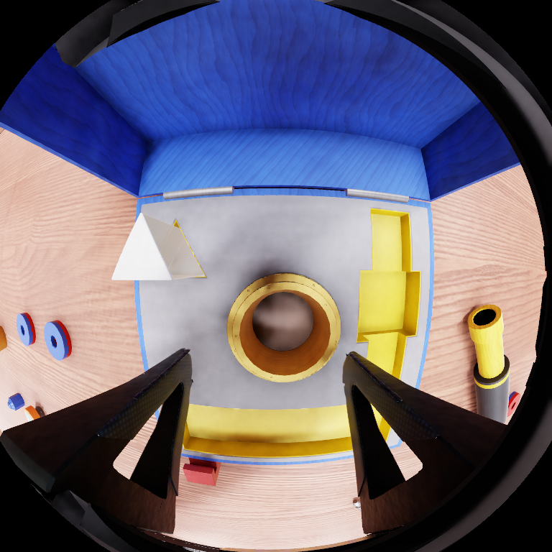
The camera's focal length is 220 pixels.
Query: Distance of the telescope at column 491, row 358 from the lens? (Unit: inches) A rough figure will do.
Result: 4 in
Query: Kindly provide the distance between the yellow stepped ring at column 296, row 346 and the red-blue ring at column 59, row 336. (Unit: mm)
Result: 208 mm
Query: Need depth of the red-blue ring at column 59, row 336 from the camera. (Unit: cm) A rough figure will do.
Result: 13 cm
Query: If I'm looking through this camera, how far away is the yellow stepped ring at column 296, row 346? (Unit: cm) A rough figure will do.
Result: 13 cm
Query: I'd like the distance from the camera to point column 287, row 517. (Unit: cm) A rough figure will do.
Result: 15 cm
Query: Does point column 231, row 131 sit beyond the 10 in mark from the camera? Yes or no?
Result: no
